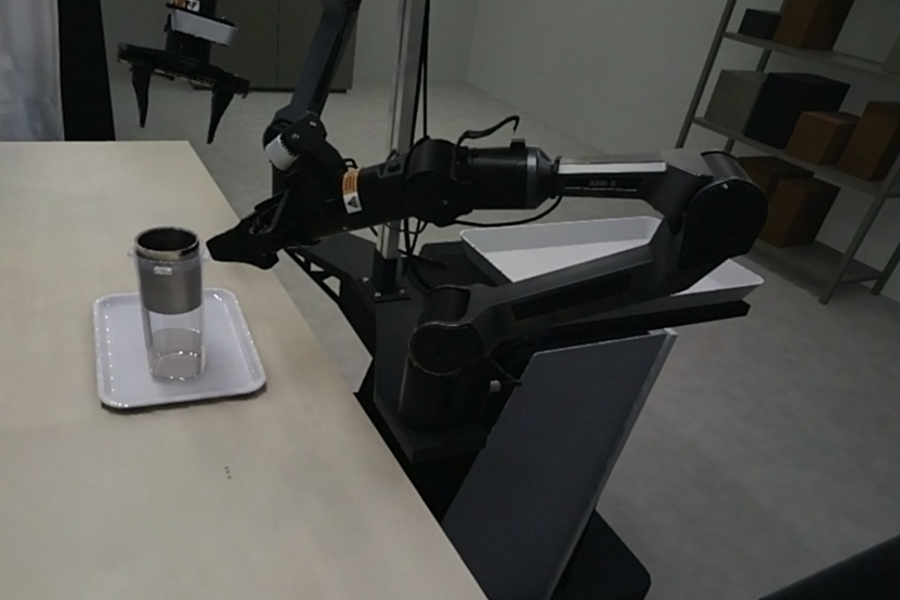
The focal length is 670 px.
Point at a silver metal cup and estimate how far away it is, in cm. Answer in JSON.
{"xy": [157, 239], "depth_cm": 78.5}
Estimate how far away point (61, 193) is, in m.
1.255
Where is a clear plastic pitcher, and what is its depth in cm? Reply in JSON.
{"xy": [159, 298], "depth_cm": 75.9}
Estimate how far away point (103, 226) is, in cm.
116.3
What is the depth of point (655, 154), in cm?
59.0
